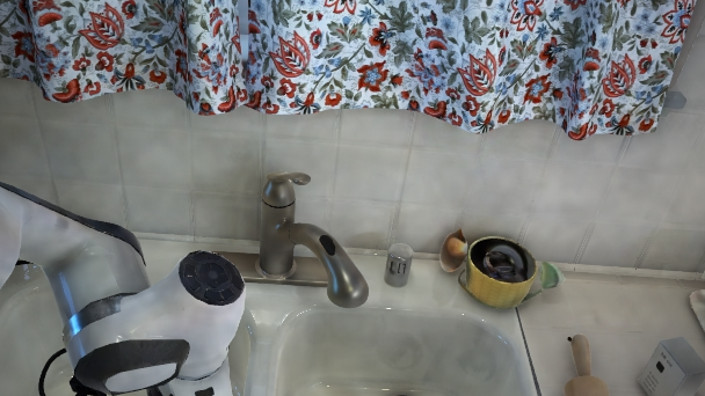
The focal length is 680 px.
measured distance the wooden rolling pin at (584, 394) to the faucet at (276, 236) - 48.9 cm
front-most of the wooden rolling pin at (584, 394), the spot at pixel (370, 175) - the wooden rolling pin at (584, 394)
depth reading for the brown hollow shell at (456, 250) - 110.9 cm
the small gray box at (674, 391) range from camera - 94.1 cm
camera depth of the faucet at (276, 236) - 102.0 cm
